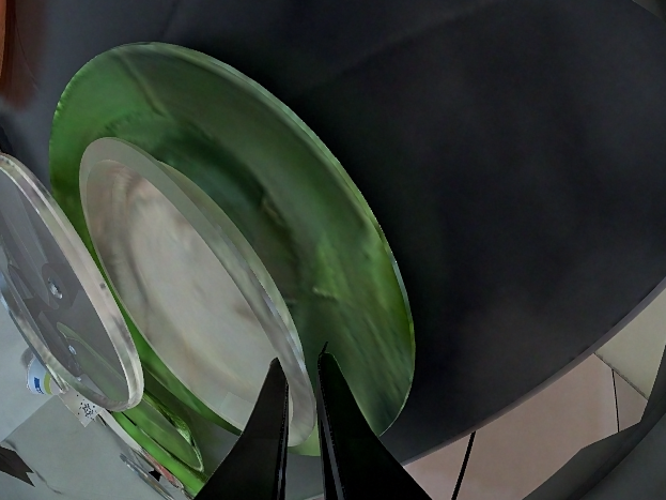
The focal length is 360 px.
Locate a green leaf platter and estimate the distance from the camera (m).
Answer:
(175, 438), 0.318 m

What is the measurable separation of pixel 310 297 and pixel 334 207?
0.043m

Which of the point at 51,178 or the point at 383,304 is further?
the point at 51,178

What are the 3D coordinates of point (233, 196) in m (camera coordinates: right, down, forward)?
(-0.032, -0.017, 0.109)

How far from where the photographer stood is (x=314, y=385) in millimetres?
138

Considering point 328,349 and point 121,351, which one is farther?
point 121,351

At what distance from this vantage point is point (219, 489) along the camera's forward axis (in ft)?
0.164

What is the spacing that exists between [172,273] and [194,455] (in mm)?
283

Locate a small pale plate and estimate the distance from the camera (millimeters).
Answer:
(173, 264), 124 millimeters

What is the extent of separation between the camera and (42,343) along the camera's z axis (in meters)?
0.223

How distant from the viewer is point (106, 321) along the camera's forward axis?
137 millimetres

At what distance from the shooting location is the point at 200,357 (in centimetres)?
15.7

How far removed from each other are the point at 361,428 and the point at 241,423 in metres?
0.086

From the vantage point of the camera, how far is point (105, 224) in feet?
0.445

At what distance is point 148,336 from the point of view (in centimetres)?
16.0

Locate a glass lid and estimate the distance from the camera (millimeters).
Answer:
[51, 274], 178 millimeters

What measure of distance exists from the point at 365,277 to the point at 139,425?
0.398 metres

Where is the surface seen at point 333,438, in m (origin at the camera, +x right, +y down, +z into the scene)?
(0.001, 0.039, 0.066)

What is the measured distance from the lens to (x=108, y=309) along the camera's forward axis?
138 millimetres

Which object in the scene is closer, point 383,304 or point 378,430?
point 383,304
